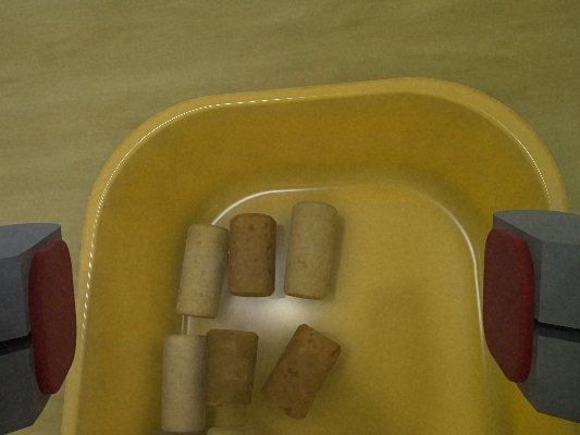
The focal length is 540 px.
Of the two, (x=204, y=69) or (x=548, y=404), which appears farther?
(x=204, y=69)

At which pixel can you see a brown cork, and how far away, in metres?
(257,269), 0.229 metres

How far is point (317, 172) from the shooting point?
0.252m

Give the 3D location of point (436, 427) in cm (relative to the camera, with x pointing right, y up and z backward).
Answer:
(5.9, -8.4, -21.9)

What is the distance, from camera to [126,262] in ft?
0.711

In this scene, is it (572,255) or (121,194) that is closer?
(572,255)

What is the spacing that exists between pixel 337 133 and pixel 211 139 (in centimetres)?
5.2

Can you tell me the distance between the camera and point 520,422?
20.0cm

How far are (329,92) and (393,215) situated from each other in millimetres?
73

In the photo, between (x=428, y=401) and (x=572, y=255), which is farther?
(x=428, y=401)

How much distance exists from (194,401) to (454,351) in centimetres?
10.9

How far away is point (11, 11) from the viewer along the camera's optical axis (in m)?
0.322

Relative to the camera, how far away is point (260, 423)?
0.231m

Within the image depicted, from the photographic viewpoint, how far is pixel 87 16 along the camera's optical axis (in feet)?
1.019

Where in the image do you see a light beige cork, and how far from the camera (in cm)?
(312, 275), 22.5 cm

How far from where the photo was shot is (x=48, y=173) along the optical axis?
287 mm

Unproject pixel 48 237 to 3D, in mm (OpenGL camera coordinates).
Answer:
(-55, -5, -121)

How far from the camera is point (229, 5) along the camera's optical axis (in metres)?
0.295

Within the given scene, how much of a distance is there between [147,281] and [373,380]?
105 mm
